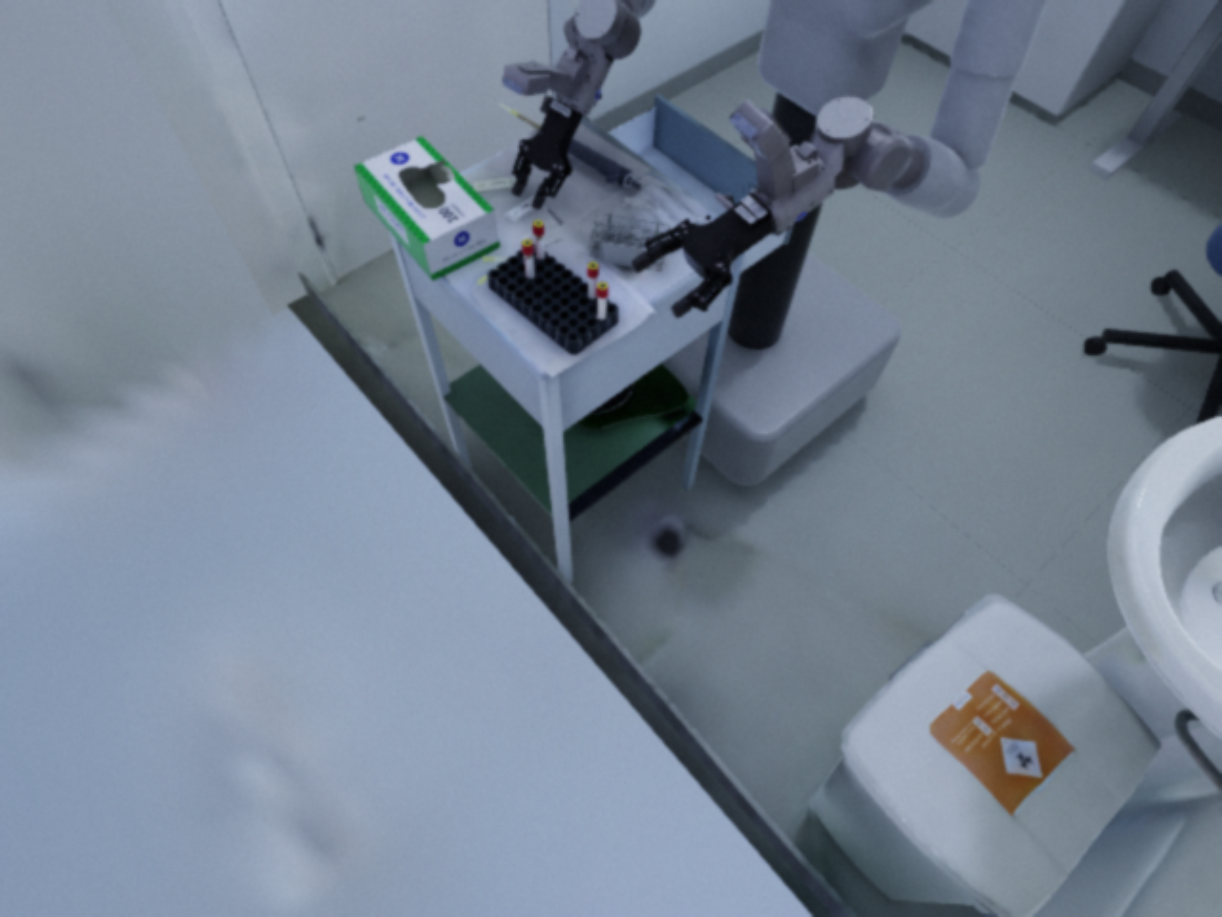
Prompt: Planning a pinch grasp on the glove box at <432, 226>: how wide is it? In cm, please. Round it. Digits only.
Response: 13

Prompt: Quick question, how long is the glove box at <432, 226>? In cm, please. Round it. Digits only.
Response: 22

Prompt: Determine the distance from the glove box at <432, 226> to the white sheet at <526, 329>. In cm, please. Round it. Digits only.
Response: 19

